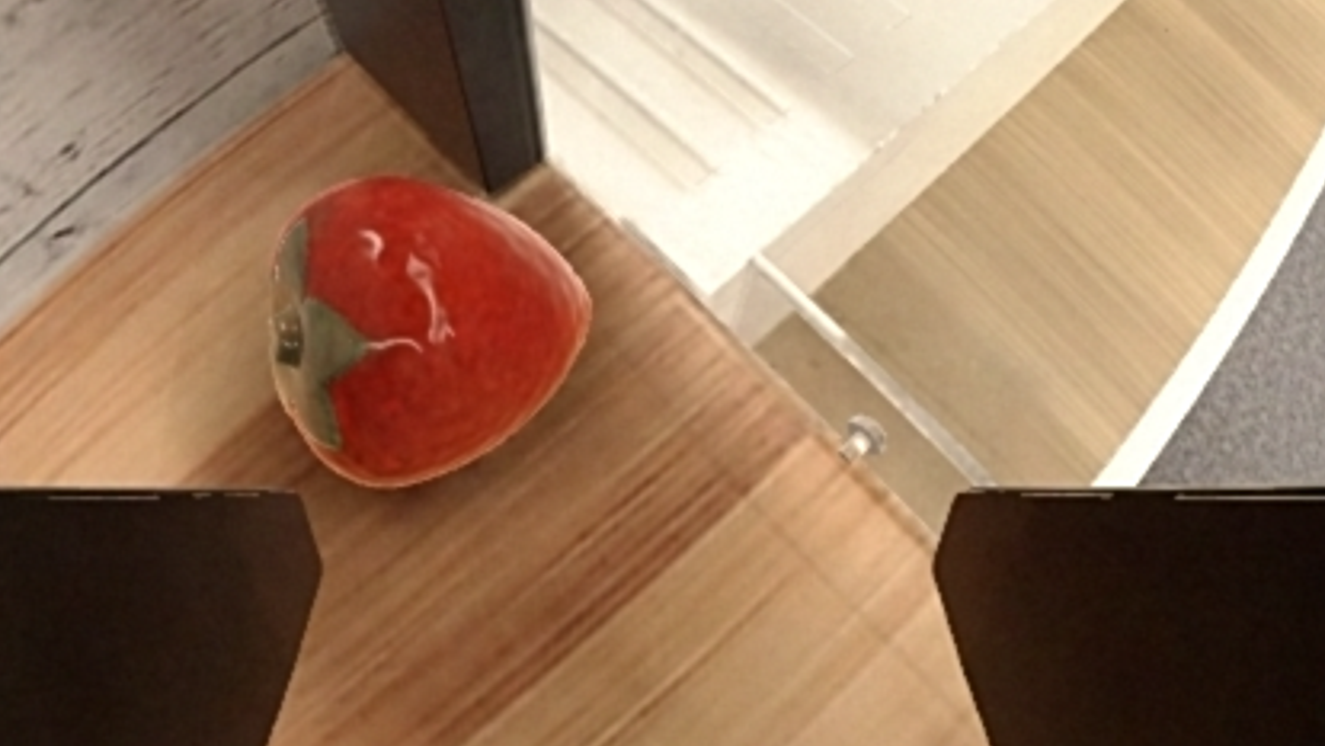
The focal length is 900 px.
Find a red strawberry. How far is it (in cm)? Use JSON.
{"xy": [398, 398], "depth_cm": 10.0}
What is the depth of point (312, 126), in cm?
15.5
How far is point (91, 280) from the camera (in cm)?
14.5
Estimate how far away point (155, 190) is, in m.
0.151
